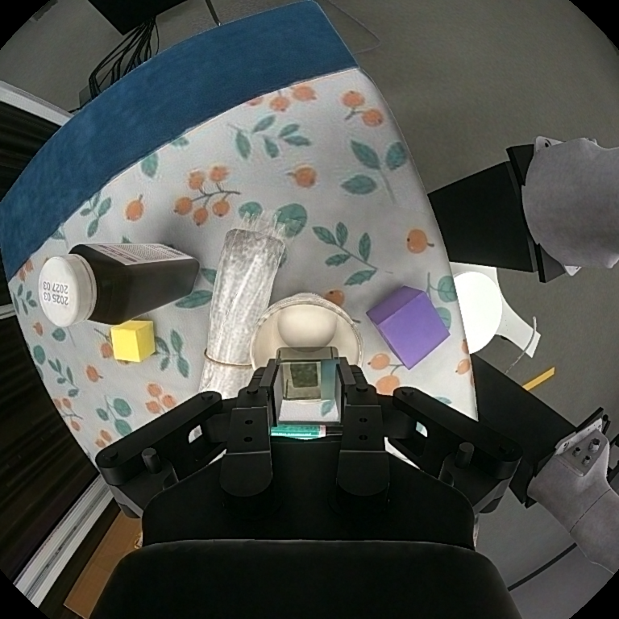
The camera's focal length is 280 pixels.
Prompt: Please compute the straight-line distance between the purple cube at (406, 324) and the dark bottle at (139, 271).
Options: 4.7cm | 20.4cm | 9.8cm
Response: 20.4cm

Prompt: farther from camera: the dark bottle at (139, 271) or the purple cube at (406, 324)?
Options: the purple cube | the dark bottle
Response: the purple cube

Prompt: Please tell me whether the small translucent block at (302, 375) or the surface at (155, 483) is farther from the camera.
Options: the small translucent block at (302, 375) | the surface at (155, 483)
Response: the small translucent block at (302, 375)

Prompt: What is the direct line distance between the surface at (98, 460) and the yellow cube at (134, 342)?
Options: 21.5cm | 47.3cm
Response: 21.5cm

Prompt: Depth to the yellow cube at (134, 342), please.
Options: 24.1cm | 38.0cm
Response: 24.1cm

